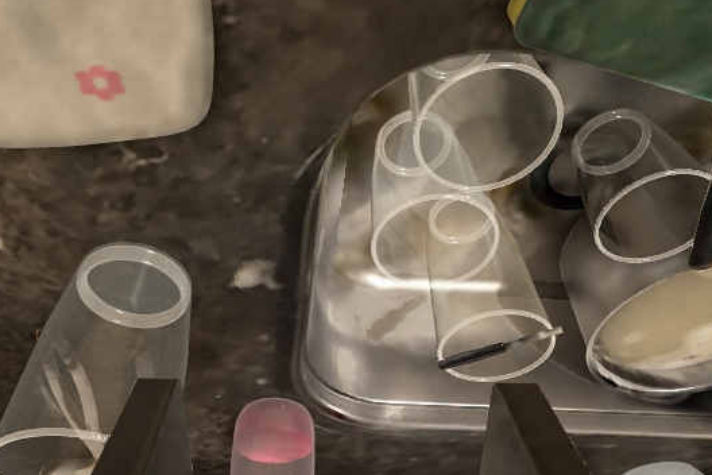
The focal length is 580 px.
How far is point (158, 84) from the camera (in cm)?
25.2
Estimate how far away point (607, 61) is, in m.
0.23
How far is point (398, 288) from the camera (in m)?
0.56
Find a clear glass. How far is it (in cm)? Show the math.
Position in the image: (643, 188)
Endpoints: (622, 108), (668, 256)
Span in pixels = sqrt((668 - 622)^2 + (256 - 108)^2) = 155 px
Physical span ≈ 11.3 cm
Distance = focal length * physical span / span in pixels = 580 * 11.3 / 155 = 42.3 cm
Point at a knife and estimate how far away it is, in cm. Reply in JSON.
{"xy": [486, 354], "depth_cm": 40.5}
